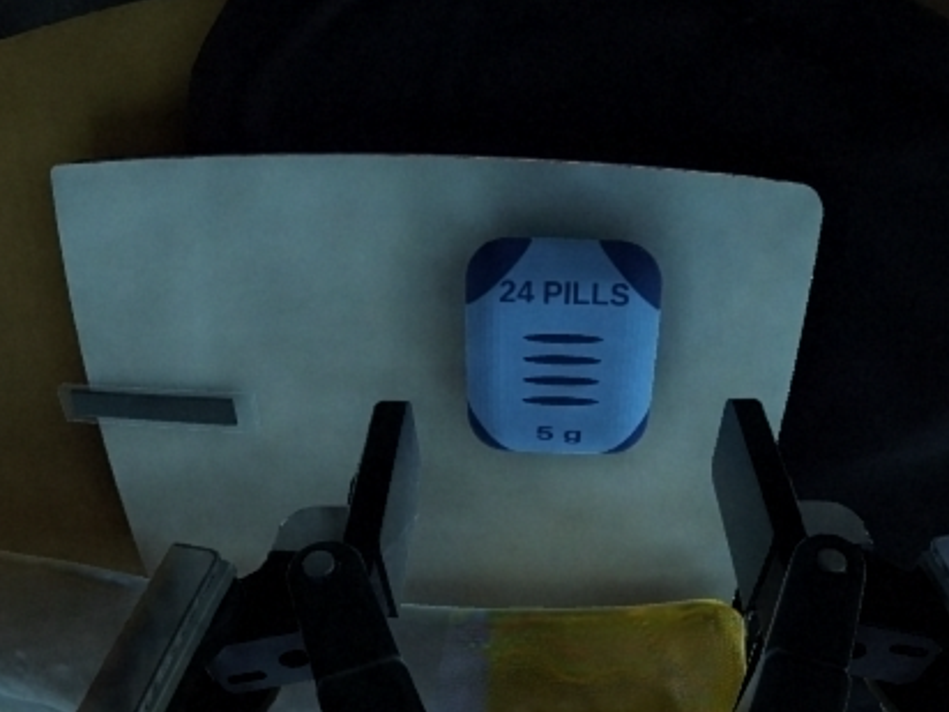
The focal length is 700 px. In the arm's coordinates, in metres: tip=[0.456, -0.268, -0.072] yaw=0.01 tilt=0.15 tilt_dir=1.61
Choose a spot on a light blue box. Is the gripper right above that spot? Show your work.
Light blue box: at (544, 346)
Where the gripper would land: (567, 393)
Gap right in the picture ≈ -0.005 m
Gap up in the picture ≈ 0.011 m
Picture right, in the arm's axes = (cos(yaw), sin(yaw)) = (cos(0.01), sin(0.01)) = (1.000, 0.010)
Picture up, in the arm's axes = (-sin(yaw), cos(yaw)) = (-0.010, 1.000)
Move = gap right × picture right + gap up × picture up = -0.005 × (1.000, 0.010) + 0.011 × (-0.010, 1.000) = (-0.005, 0.011) m
New position = tip + move = (0.456, -0.268) + (-0.005, 0.011) = (0.451, -0.257) m
Length of the move = √((-0.005)² + 0.011²) = 0.012 m
Lined up (within 0.02 m)? 0.012 < 0.02, so yes
